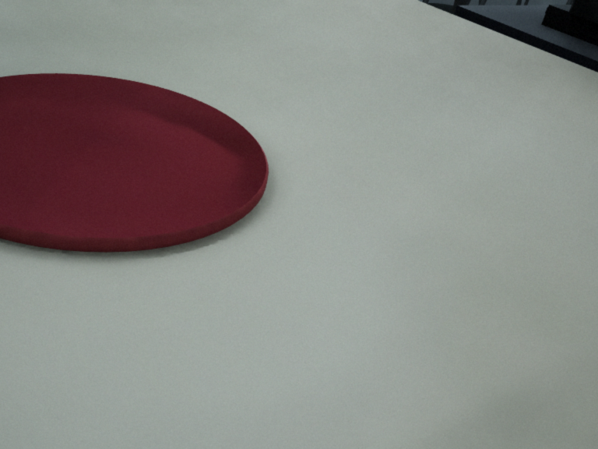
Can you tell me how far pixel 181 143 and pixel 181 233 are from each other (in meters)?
0.042

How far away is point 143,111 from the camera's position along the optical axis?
0.185 m

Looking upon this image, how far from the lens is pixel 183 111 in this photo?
7.53 inches

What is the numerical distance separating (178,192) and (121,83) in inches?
2.56

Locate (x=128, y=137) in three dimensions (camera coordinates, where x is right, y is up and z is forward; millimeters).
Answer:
(-44, 22, 170)

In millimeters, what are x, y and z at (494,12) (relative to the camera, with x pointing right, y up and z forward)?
(129, 141, 447)

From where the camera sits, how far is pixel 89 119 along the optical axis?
17.4 cm

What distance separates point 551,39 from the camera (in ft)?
1.341

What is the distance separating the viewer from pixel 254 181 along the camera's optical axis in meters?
0.164

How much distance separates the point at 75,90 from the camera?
18.8 cm

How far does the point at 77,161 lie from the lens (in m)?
0.154

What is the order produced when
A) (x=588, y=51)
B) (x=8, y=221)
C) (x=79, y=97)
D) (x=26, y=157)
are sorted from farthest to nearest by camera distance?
(x=588, y=51) > (x=79, y=97) > (x=26, y=157) > (x=8, y=221)

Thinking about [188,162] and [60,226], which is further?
[188,162]

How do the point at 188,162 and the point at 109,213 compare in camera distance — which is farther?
the point at 188,162

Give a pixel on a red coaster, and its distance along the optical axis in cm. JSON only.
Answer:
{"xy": [50, 166], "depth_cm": 14.9}

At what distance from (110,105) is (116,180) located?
4.2 centimetres

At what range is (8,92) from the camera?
0.178 meters
